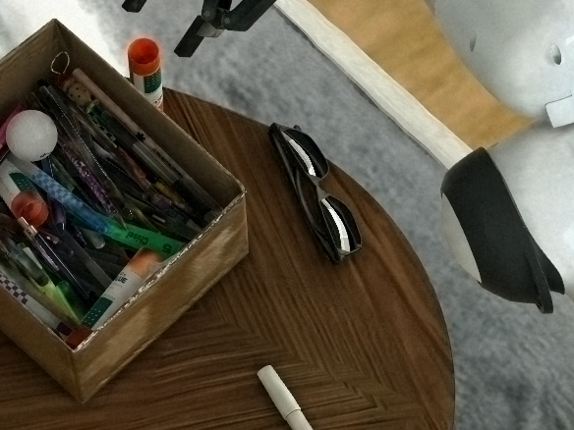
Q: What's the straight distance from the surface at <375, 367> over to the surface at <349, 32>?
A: Approximately 1.30 metres.
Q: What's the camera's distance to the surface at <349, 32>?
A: Approximately 3.46 metres.
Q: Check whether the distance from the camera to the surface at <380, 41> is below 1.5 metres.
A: No.
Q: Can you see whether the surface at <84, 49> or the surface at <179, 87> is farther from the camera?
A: The surface at <179, 87>.
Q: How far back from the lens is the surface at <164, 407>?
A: Approximately 2.19 metres.
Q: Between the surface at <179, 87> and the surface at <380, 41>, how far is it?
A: Approximately 0.62 metres.
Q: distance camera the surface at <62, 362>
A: Approximately 2.14 metres.
